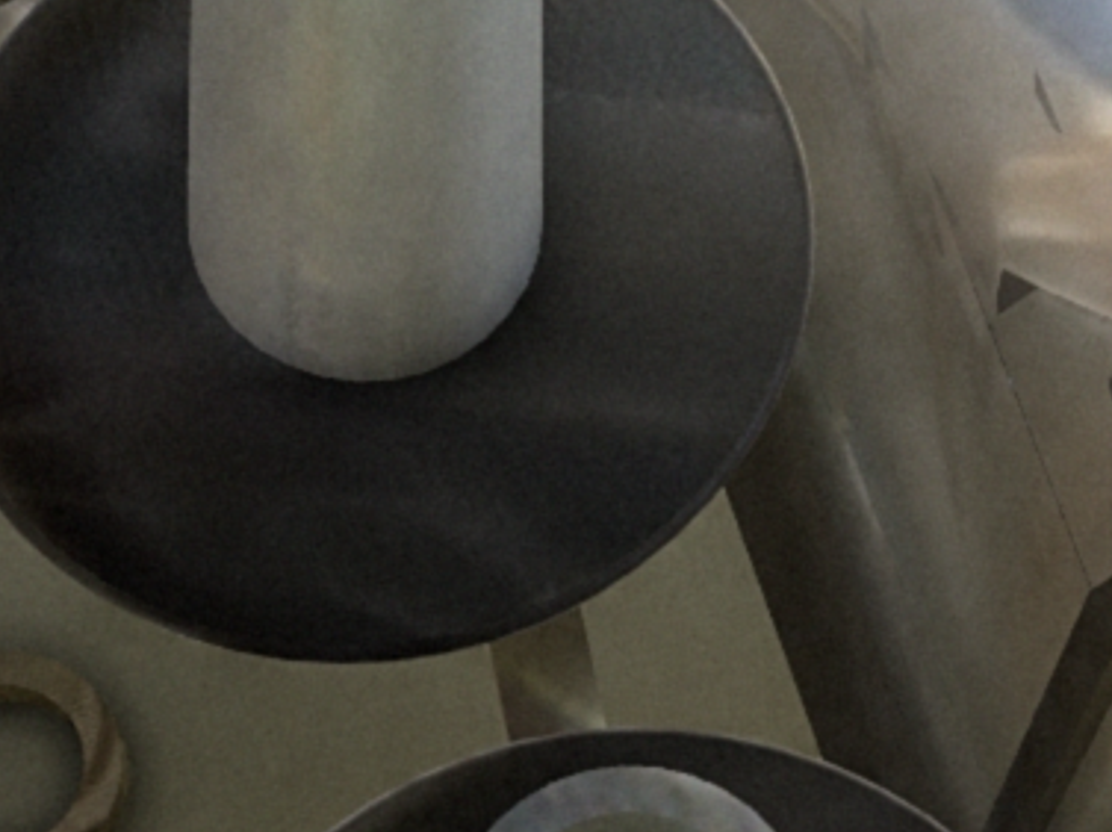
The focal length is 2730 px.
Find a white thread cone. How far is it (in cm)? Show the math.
Location: (328, 199)
Endpoints: (192, 36), (541, 36)
Span in pixels = 541 - 192 = 349 px
True span ~ 4.2 cm
Distance from the camera = focal length * true span / span in pixels = 2730 * 4.2 / 349 = 32.9 cm
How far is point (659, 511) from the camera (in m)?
0.372
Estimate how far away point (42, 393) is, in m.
0.384
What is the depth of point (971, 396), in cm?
54.1
